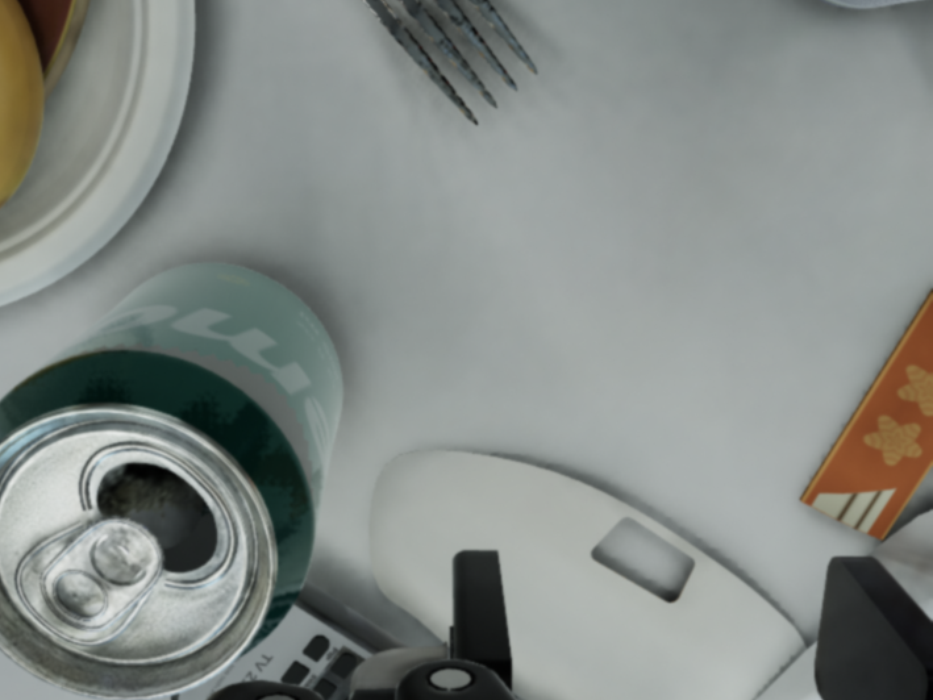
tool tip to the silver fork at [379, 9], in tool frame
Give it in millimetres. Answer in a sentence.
The fingertips need to go 50 mm left, 93 mm up and 138 mm forward.

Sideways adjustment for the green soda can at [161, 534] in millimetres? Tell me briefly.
Roughly 83 mm left.

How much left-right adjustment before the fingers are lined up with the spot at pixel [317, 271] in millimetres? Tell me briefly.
Roughly 67 mm left.

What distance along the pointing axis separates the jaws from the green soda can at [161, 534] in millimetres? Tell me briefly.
About 29 mm.

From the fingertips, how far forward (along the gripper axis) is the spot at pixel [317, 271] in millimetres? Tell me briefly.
Roughly 140 mm ahead of the tips.

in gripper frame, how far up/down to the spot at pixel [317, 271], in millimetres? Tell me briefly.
Shift 29 mm up.

